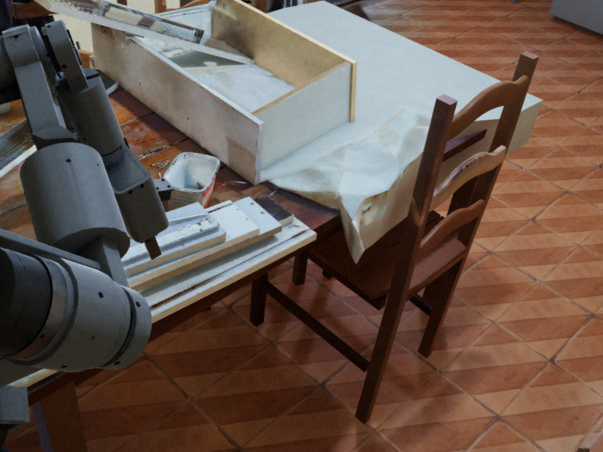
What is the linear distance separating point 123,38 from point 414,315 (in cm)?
129.2

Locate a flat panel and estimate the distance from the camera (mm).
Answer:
[127, 23], 1462 mm

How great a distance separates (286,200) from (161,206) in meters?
0.583

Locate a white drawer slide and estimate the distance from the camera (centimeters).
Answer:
(192, 231), 111.1 centimeters

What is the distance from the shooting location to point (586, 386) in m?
2.077

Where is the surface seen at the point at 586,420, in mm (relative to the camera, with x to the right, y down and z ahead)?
(847, 578, 1975)

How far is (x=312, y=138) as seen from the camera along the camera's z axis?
1.512 metres

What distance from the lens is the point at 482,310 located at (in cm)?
229.3

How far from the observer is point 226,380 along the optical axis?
1965mm

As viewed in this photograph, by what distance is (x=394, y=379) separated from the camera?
2.022m

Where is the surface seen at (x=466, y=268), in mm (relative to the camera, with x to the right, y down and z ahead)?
(609, 156, 2457)

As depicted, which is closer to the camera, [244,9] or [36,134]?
[36,134]

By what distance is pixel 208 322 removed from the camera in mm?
2136

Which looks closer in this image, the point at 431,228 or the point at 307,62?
the point at 307,62

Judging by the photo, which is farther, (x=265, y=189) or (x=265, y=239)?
(x=265, y=189)

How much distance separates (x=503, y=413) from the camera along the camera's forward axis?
1.964 metres

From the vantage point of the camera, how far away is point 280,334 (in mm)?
2123

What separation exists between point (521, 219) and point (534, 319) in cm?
57.3

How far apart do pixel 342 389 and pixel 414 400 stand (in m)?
0.213
